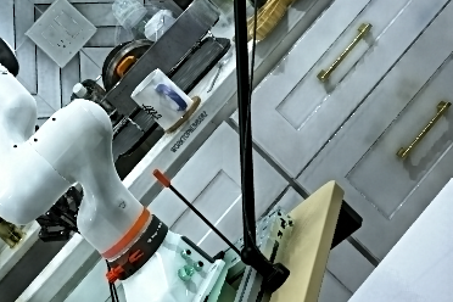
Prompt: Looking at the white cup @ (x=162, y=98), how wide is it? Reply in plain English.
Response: Maybe 0.08 meters.

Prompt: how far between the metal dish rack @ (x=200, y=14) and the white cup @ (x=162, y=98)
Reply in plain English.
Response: Roughly 0.26 meters.

